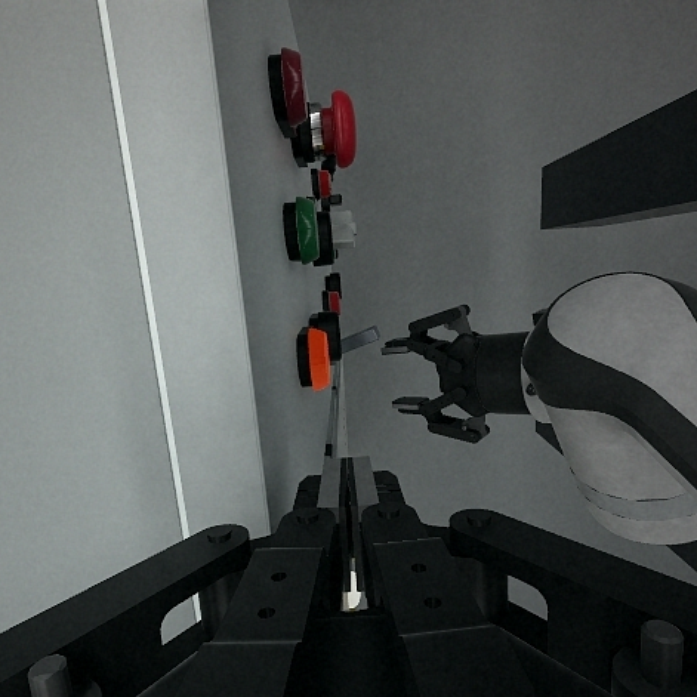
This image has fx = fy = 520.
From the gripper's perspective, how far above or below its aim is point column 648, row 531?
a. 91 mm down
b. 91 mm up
a
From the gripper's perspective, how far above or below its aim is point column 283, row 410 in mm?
19 mm up
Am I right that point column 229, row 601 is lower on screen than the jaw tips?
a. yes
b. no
a
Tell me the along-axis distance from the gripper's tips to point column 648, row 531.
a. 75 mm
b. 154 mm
b
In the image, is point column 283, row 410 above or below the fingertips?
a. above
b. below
a
